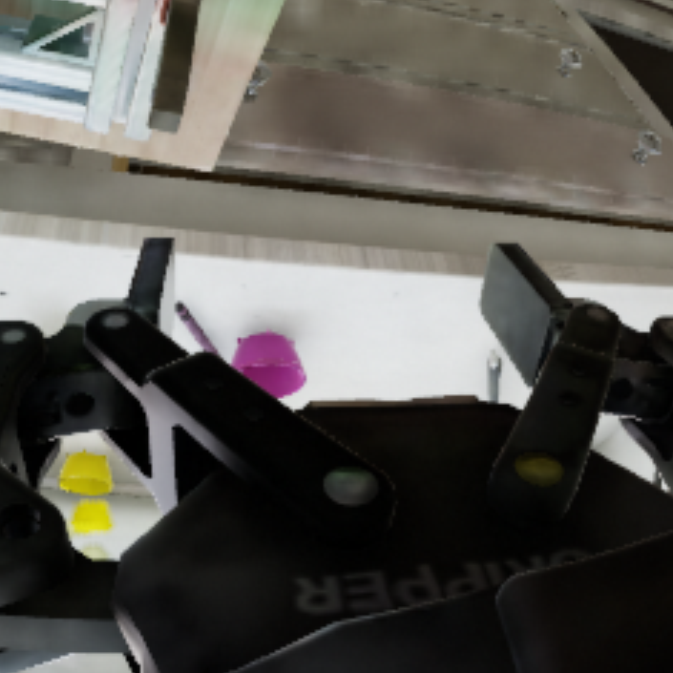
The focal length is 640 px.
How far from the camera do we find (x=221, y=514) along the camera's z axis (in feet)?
0.27

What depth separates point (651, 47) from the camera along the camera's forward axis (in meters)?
1.04

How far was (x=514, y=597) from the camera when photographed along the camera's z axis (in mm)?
42

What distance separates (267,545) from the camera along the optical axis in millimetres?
77

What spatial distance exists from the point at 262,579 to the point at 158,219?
0.41m

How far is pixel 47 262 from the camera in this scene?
0.40 meters

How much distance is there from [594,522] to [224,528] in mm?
50

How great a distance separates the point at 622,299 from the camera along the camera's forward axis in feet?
1.77

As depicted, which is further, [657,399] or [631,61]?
[631,61]

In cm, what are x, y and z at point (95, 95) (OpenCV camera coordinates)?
(-12.3, -12.1, 29.5)

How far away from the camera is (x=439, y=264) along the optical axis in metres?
0.47

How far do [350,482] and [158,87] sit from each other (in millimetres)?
203

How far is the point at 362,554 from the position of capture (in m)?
0.08

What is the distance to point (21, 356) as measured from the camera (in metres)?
0.10

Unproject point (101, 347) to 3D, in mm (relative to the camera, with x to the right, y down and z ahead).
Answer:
(-40, 3, 105)

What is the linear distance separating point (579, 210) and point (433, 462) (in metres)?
0.56

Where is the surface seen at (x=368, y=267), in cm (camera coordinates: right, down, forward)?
(2.2, -4.8, 44.8)

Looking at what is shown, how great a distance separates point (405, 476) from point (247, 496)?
2.2cm

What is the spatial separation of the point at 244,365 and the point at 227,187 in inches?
5.43
